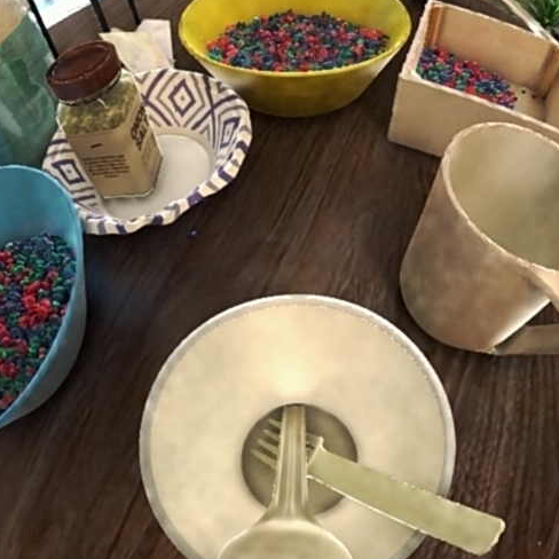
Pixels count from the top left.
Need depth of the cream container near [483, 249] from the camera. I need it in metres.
approx. 0.149 m
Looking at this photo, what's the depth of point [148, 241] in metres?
approx. 0.278 m
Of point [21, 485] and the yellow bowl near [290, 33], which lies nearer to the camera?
point [21, 485]
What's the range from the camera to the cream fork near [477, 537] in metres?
approx. 0.077 m
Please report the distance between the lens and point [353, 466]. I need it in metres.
approx. 0.132 m
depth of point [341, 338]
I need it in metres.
approx. 0.143 m
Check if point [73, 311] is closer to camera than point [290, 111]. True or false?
true
